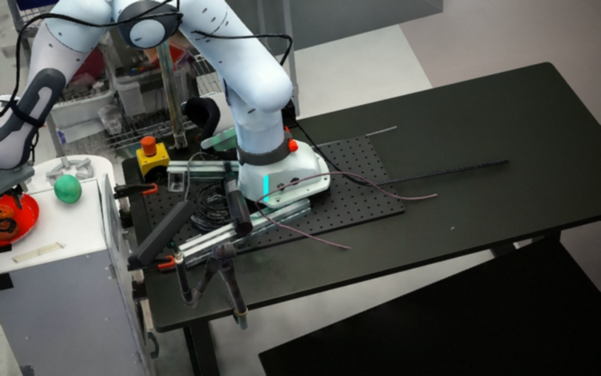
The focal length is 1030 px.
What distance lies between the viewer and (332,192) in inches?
100.24

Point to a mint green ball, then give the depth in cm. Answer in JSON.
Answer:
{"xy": [69, 187], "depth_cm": 240.7}

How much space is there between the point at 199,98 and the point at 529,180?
0.854 m

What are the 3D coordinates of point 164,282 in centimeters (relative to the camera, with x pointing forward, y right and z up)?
(238.4, -31.4, -21.8)

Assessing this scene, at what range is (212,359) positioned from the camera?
283.1 centimetres

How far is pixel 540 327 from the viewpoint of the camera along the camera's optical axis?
7.240ft

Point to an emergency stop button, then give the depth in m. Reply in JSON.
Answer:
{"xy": [149, 160], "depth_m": 2.616}

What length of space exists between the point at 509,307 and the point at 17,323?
1.130 m

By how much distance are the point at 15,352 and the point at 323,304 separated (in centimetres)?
107.6

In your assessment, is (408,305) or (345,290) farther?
(345,290)

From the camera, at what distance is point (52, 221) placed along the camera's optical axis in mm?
2409

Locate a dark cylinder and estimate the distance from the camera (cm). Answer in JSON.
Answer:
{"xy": [244, 227], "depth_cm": 239.3}

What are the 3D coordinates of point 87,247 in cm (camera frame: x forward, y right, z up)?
(233.6, -48.3, -13.4)

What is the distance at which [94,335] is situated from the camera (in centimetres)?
249.6

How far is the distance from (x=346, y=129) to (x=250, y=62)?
24.37 inches

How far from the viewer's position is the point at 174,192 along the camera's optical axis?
8.491 ft

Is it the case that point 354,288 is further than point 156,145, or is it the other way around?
point 354,288

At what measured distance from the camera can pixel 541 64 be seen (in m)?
2.877

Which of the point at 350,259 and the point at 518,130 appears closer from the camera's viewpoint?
the point at 350,259

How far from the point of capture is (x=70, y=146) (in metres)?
3.918
